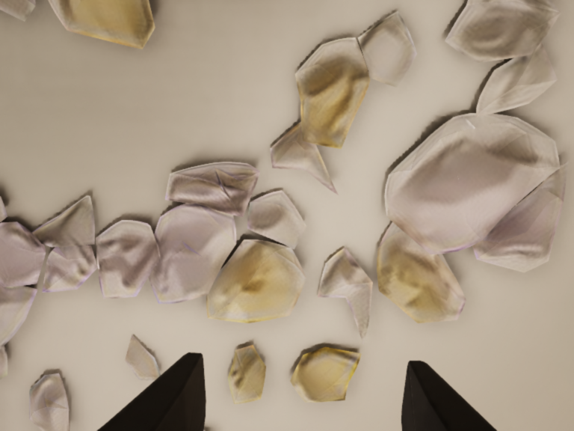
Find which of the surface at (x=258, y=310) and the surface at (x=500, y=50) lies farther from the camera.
The surface at (x=258, y=310).
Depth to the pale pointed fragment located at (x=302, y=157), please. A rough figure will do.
20 cm.
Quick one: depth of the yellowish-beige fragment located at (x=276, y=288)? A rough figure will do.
22 cm.
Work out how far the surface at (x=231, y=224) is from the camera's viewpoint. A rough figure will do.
21 cm.
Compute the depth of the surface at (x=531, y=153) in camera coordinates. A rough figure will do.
20 cm.
